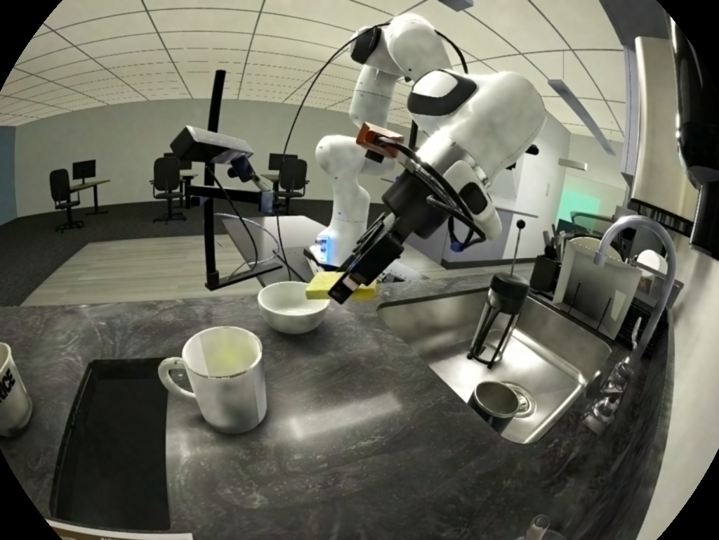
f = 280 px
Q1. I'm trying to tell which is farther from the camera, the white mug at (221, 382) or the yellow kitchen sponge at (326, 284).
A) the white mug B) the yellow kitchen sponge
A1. B

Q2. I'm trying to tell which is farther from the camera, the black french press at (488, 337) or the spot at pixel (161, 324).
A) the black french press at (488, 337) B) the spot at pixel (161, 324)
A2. A

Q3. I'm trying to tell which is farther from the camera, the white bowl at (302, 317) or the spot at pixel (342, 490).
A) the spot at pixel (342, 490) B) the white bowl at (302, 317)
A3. B

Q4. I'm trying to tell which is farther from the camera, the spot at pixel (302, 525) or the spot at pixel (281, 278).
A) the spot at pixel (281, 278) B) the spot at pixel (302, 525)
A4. A

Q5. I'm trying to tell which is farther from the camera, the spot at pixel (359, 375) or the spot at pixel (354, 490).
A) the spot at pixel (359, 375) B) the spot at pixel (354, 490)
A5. A

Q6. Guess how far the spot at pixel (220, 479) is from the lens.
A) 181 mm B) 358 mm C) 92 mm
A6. A

